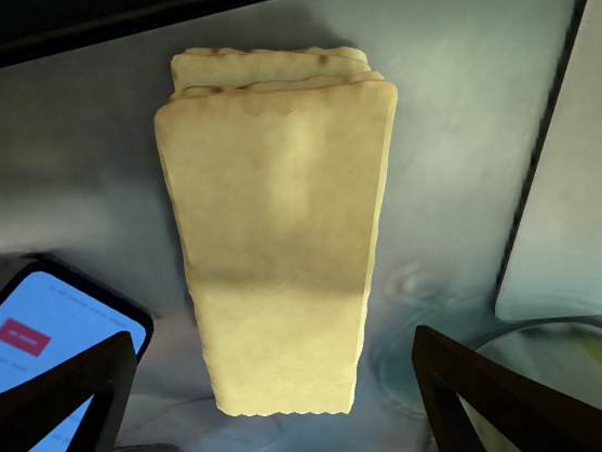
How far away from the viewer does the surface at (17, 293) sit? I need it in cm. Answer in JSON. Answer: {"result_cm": 17.1}
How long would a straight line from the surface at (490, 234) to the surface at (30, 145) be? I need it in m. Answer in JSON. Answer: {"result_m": 0.233}
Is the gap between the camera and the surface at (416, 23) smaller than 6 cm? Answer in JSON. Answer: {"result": false}
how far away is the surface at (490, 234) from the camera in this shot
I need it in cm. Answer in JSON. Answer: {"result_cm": 19.3}
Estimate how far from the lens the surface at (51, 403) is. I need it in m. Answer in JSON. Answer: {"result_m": 0.069}
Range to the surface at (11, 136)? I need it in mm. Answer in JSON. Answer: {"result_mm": 155}
